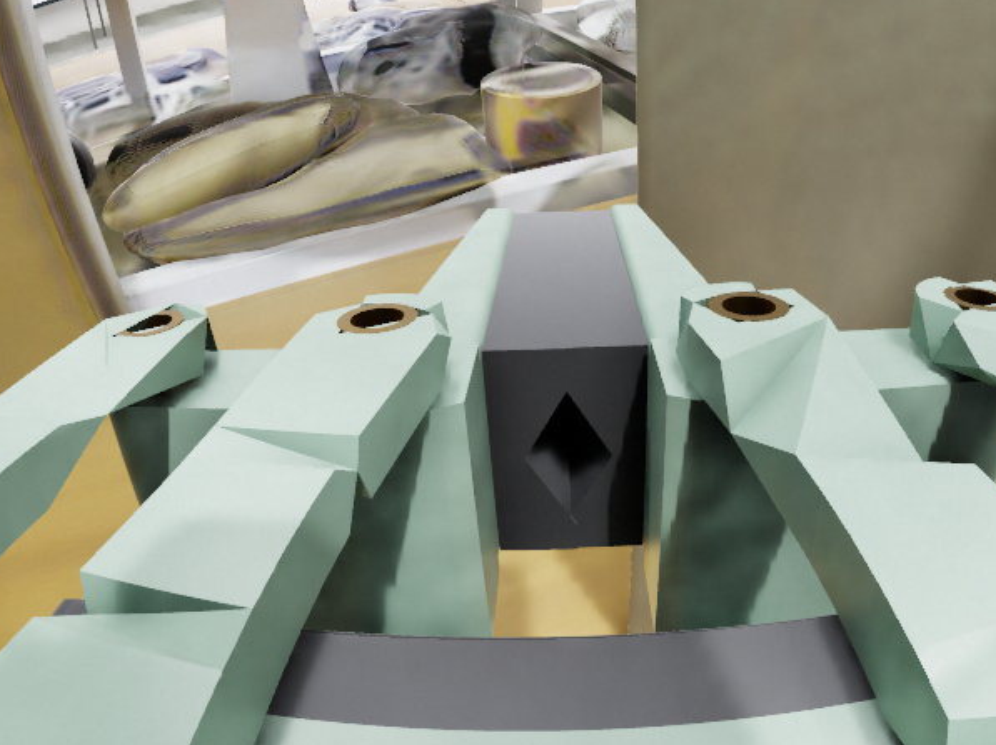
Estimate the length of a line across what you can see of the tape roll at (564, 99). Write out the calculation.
Actual span ~ 8.1 cm
Opposite edges: (483, 121), (601, 110)
Span in pixels = sqrt((601 - 483)**2 + (121 - 110)**2) = 119 px
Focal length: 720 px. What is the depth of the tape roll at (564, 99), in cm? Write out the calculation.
Depth = focal length * actual span / span in pixels = 720 * 8.1 / 119 = 49.0 cm
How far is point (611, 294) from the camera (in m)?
0.071
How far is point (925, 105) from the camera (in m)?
0.093
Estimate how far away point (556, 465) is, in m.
0.070
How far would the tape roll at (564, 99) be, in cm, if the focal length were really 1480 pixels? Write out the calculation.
Depth = focal length * actual span / span in pixels = 1480 * 8.1 / 119 = 100.7 cm
